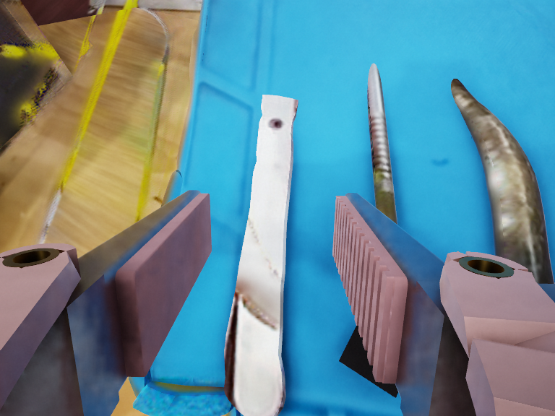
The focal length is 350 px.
<question>Give the 3D distance separating the surface at <88, 6> and the surface at <522, 137>. Answer in a sentence.</question>
<answer>The distance separating the surface at <88, 6> and the surface at <522, 137> is roughly 0.365 metres.</answer>
<question>Distance of the surface at <123, 144> from the lens? Answer in a sentence.</question>
<answer>The distance from the camera to the surface at <123, 144> is 0.253 metres.</answer>
<question>At what distance from the camera does the surface at <58, 14> appear? Answer in a sentence.</question>
<answer>In this image, the depth of the surface at <58, 14> is roughly 0.320 metres.</answer>
<question>Need the closer of the surface at <332, 165> and the dark curved tapered handle @ <509, 228> to the camera. Answer in a sentence.</question>
<answer>Of the dark curved tapered handle @ <509, 228> and the surface at <332, 165>, the one nearer the lens is the dark curved tapered handle @ <509, 228>.</answer>
